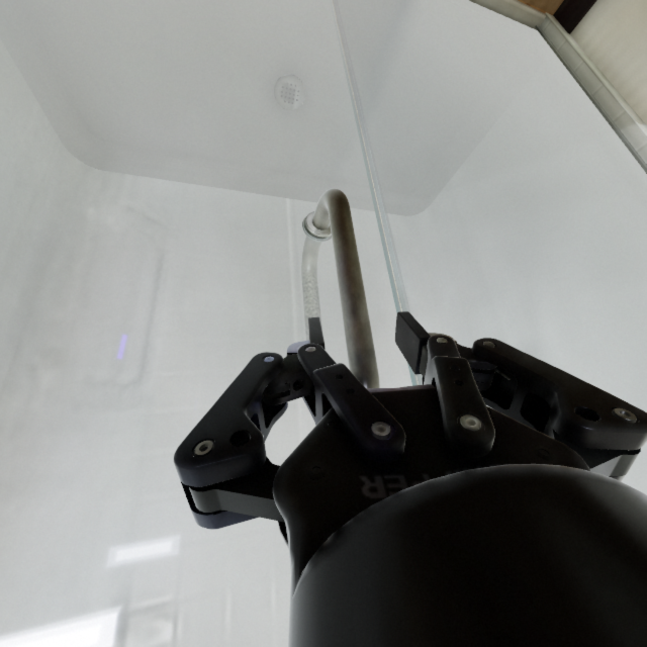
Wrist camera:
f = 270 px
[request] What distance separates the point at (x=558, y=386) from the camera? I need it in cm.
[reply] about 9 centimeters
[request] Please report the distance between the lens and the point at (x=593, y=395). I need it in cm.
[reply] about 9 centimeters
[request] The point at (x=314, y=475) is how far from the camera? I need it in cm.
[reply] about 7 centimeters
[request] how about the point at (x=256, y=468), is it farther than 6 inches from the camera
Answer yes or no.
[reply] no
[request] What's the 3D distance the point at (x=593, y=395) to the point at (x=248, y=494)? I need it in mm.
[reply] about 111 millimeters
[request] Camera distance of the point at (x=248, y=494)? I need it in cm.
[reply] about 7 centimeters
